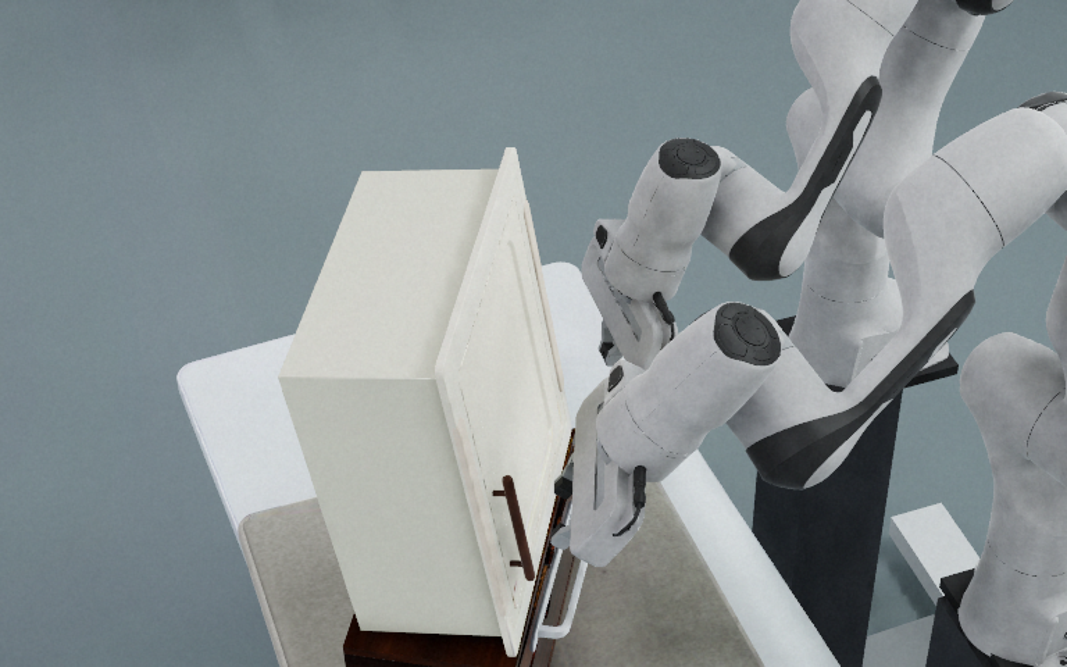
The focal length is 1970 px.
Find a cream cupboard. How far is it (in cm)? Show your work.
Pixel: (453, 460)
Opposite edges: (379, 171), (472, 634)
Apparent size = sqrt((472 - 379)^2 + (634 - 171)^2) = 472 px
Actual size ≈ 47.9 cm
Depth = focal length * actual size / apparent size = 1970 * 47.9 / 472 = 199.9 cm
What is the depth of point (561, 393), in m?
2.195
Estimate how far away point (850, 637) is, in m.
3.039
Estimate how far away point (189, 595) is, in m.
3.529
